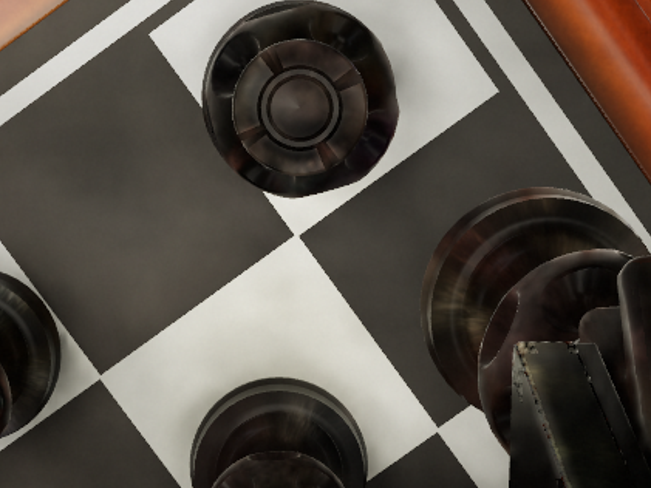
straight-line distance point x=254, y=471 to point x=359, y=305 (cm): 5.2
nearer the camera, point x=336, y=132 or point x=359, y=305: point x=336, y=132
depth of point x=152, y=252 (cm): 29.4
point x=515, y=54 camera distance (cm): 29.3
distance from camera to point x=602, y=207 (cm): 22.9
